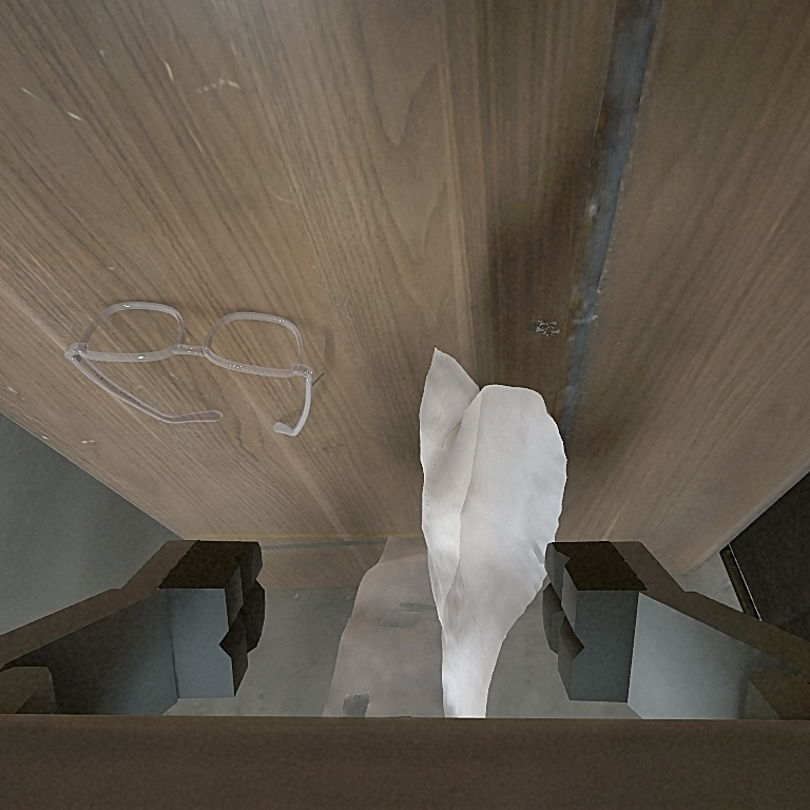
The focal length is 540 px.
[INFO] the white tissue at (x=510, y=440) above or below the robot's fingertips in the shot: Above.
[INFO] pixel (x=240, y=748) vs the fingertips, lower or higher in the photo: Lower.
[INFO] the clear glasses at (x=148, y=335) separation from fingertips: 286 millimeters.
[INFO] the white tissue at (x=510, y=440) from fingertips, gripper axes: Right by 26 millimeters, up by 12 millimeters and forward by 43 millimeters.
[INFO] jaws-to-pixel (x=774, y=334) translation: Right by 251 millimeters, up by 14 millimeters and forward by 292 millimeters.
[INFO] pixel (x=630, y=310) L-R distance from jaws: Right by 143 millimeters.
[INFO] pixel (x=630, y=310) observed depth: 350 millimeters.
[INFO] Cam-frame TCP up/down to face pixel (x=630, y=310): Up.
